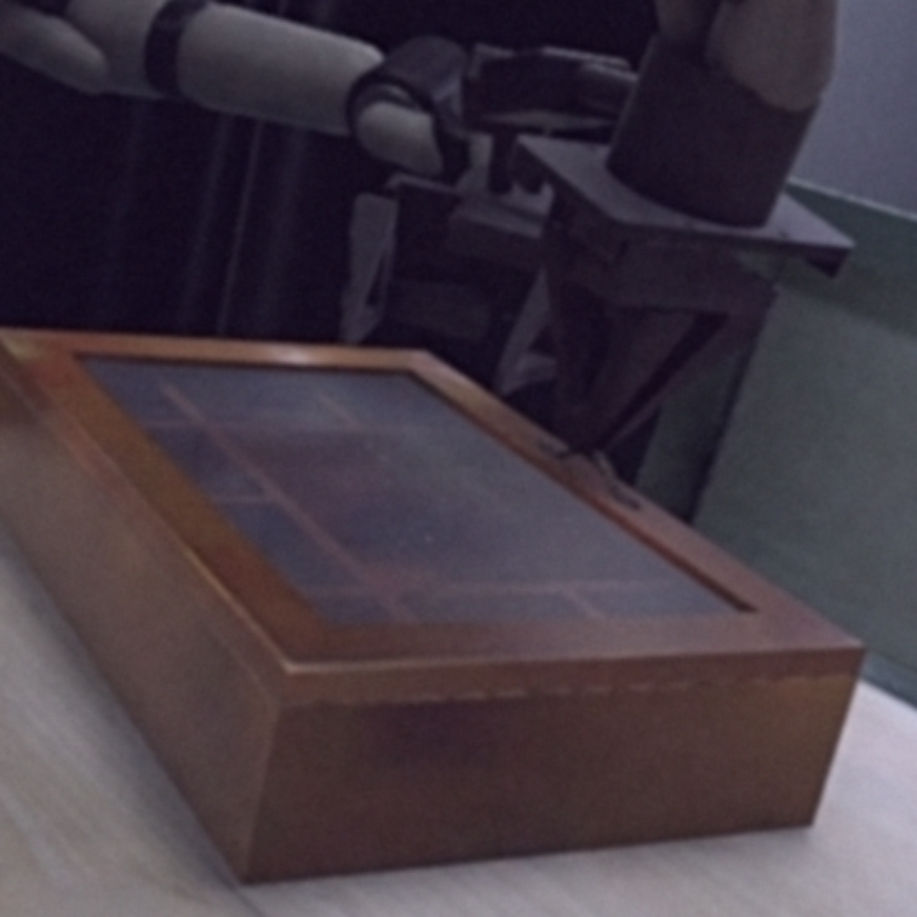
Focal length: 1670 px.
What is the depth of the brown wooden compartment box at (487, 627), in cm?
50.2
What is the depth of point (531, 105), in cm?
60.1
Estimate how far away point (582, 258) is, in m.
0.530
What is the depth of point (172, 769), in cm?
46.0
